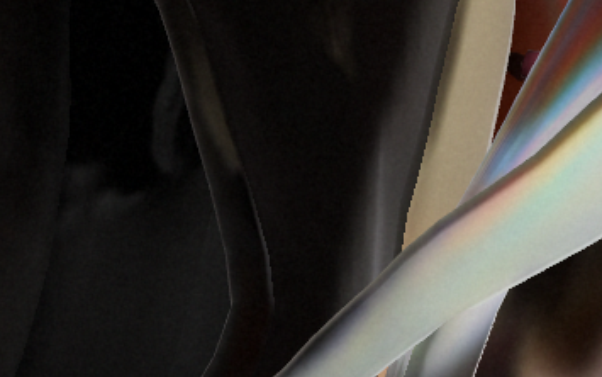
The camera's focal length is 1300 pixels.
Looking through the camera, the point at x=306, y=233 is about 20.1 centimeters away.
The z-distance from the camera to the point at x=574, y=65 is 8.2 centimeters.
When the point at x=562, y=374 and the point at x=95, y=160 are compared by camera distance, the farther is the point at x=95, y=160.
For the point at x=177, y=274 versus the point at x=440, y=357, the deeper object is the point at x=177, y=274.
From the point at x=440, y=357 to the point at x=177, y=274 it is 16.7 centimeters.
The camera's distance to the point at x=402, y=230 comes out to 24.3 centimeters.
